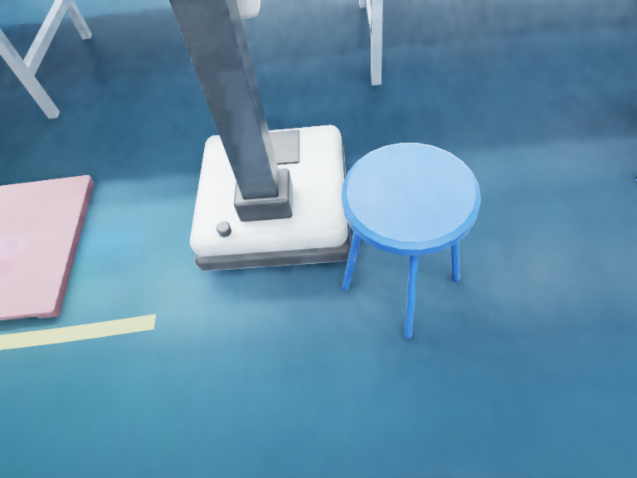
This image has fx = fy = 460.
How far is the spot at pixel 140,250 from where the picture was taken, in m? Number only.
1.60
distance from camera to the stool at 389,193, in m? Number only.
1.06
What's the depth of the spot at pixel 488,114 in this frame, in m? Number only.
1.81
